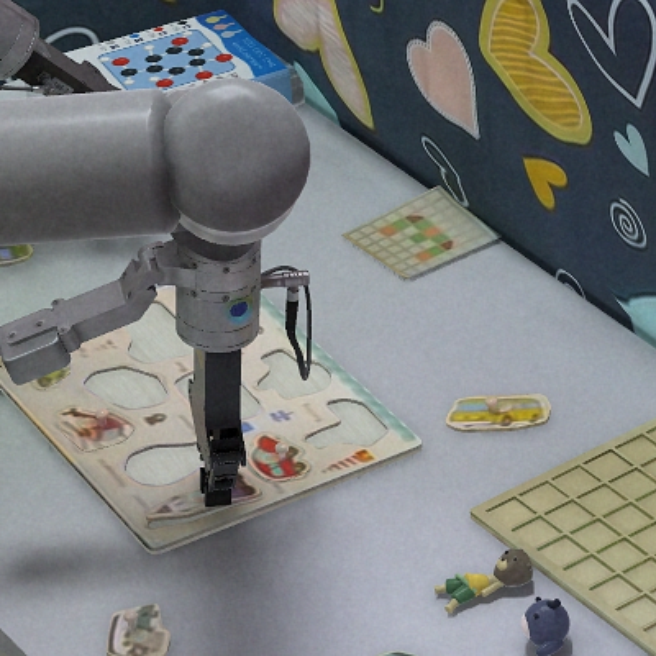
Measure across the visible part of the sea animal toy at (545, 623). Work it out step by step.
Actual size ≈ 3.4 cm
Edges: (533, 603), (560, 647)
Size in pixels = √((560 − 533)² + (647 − 603)²) = 52 px
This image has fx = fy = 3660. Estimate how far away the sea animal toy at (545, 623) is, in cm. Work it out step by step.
Distance = focal length × actual size / size in pixels = 3660 × 3.4 / 52 = 239.3 cm
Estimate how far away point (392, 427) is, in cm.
264.1
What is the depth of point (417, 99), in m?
2.836
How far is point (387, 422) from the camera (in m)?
2.647
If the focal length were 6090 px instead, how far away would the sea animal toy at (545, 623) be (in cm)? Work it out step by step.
Distance = focal length × actual size / size in pixels = 6090 × 3.4 / 52 = 398.2 cm
